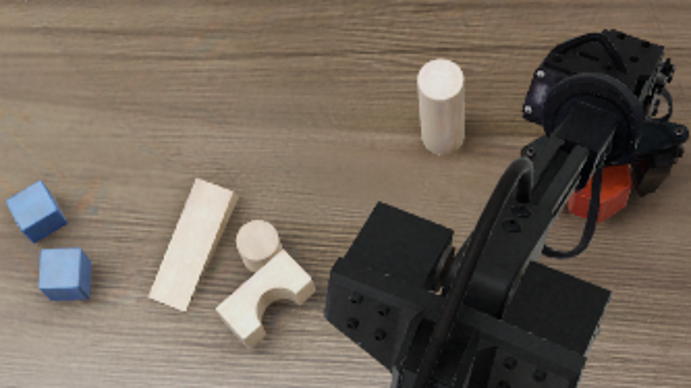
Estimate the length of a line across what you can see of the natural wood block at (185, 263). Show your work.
True span ~ 9.0 cm
Endpoints: (168, 306), (217, 187)
Apparent span = sqrt((217 - 168)**2 + (306 - 187)**2) = 129 px
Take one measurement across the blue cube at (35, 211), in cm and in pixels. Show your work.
True span ~ 3.8 cm
Endpoints: (22, 189), (49, 234)
Apparent span = sqrt((49 - 22)**2 + (234 - 189)**2) = 52 px
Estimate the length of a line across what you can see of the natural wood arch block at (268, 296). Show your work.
True span ~ 6.2 cm
Endpoints: (231, 329), (302, 267)
Apparent span = sqrt((302 - 231)**2 + (329 - 267)**2) = 94 px
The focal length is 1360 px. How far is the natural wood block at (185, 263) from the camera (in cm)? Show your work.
Distance = focal length * true span / apparent span = 1360 * 9.0 / 129 = 94.9 cm
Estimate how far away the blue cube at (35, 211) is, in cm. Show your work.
Distance = focal length * true span / apparent span = 1360 * 3.8 / 52 = 99.4 cm
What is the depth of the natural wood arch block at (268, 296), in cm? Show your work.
Distance = focal length * true span / apparent span = 1360 * 6.2 / 94 = 89.7 cm
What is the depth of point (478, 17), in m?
0.983
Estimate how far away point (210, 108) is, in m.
0.993
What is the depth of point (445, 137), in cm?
92.2
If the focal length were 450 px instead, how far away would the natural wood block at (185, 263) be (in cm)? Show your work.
Distance = focal length * true span / apparent span = 450 * 9.0 / 129 = 31.4 cm
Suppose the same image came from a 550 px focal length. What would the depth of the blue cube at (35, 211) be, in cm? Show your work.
Distance = focal length * true span / apparent span = 550 * 3.8 / 52 = 40.2 cm
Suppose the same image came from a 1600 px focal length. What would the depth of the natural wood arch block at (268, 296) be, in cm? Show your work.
Distance = focal length * true span / apparent span = 1600 * 6.2 / 94 = 105.5 cm
